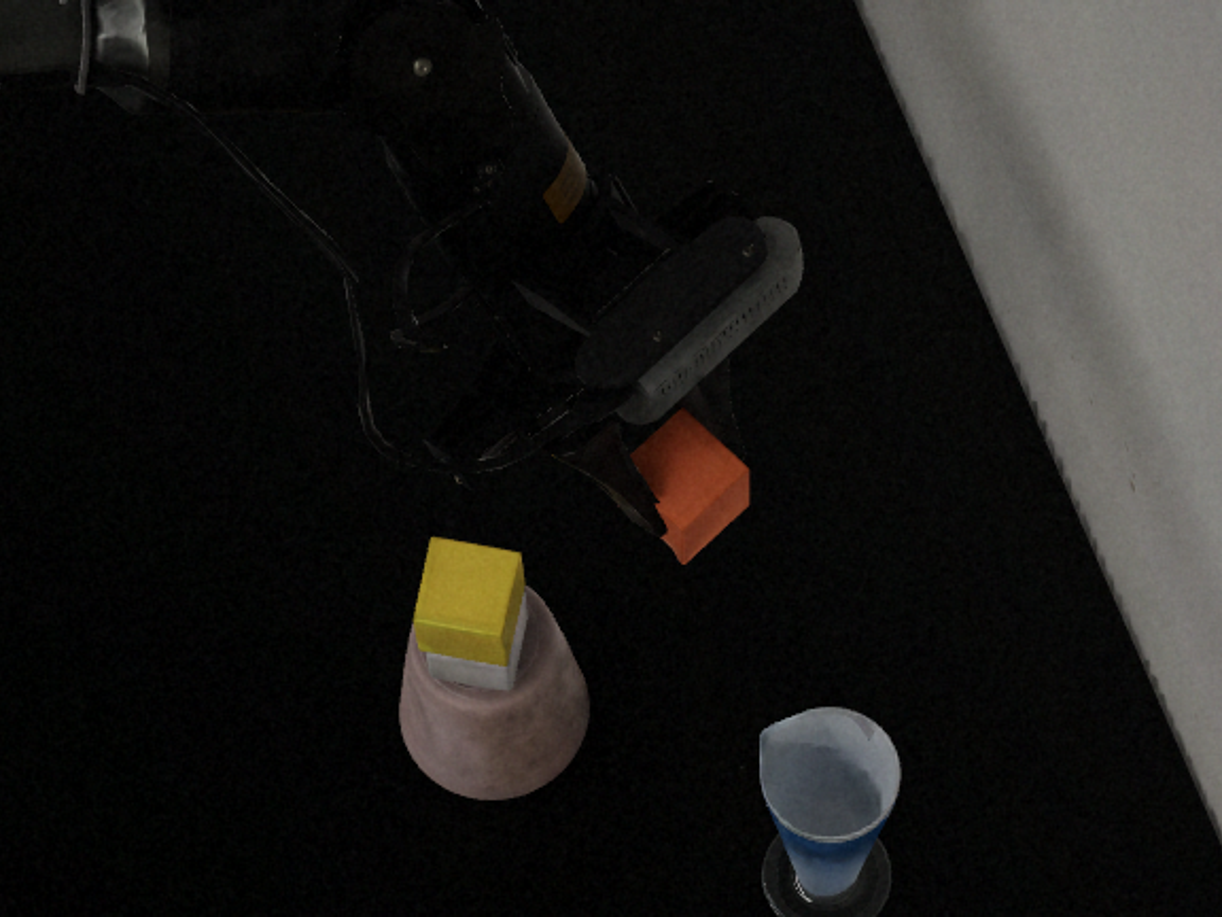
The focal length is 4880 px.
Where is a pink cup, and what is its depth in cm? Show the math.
Location: (520, 748)
Endpoints: (402, 732), (580, 671)
Size in pixels = √((580 - 402)² + (732 - 671)²) = 188 px
Real size ≈ 7.6 cm
Depth = focal length × real size / size in pixels = 4880 × 7.6 / 188 = 197.3 cm
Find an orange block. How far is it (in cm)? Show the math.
Location: (686, 468)
Endpoints: (657, 509), (725, 447)
Size in pixels = √((725 - 657)² + (509 - 447)²) = 92 px
Real size ≈ 3.4 cm
Depth = focal length × real size / size in pixels = 4880 × 3.4 / 92 = 180.3 cm
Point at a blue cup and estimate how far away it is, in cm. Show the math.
Location: (805, 790)
Endpoints: (770, 811), (890, 811)
Size in pixels = 890 - 770 = 120 px
Real size ≈ 4.4 cm
Depth = focal length × real size / size in pixels = 4880 × 4.4 / 120 = 178.9 cm
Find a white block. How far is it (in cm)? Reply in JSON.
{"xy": [442, 665], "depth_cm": 184.9}
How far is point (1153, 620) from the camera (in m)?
1.916
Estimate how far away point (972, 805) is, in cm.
193.0
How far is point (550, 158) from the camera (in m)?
1.678
